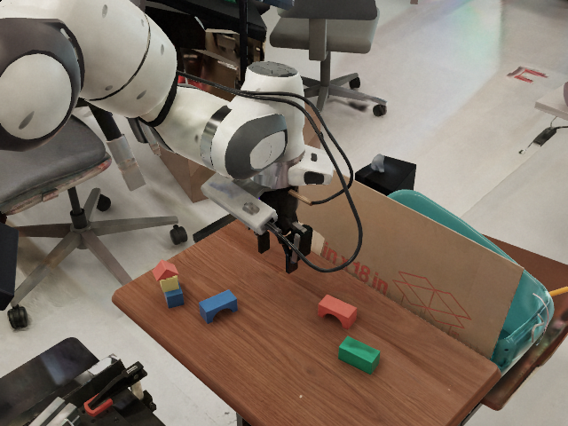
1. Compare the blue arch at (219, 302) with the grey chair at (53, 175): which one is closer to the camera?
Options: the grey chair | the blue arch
the blue arch
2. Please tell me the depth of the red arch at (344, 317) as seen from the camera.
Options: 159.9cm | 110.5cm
110.5cm
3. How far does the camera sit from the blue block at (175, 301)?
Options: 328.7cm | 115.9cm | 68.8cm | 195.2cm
115.9cm
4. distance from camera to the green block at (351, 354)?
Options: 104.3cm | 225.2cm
104.3cm
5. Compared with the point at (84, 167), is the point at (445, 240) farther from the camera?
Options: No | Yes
No
